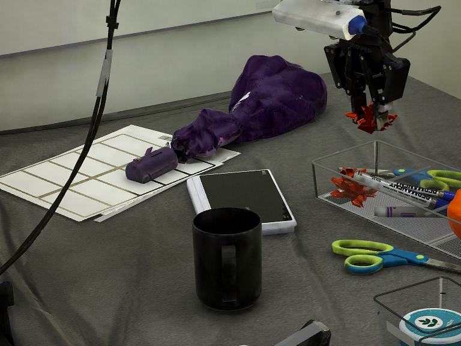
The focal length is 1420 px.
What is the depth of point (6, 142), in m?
2.23
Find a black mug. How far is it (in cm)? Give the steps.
Pixel: (239, 262)
Edge pixels: (226, 207), (228, 311)
Size in pixels = √((228 - 226)² + (311 - 207)²) = 104 px
Physical size ≈ 12.6 cm
Depth = focal length · physical size / size in pixels = 1420 · 12.6 / 104 = 172.0 cm
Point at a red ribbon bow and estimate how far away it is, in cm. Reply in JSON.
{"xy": [365, 119], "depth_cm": 187.1}
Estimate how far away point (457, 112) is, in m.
2.29
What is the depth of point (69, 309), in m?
1.69
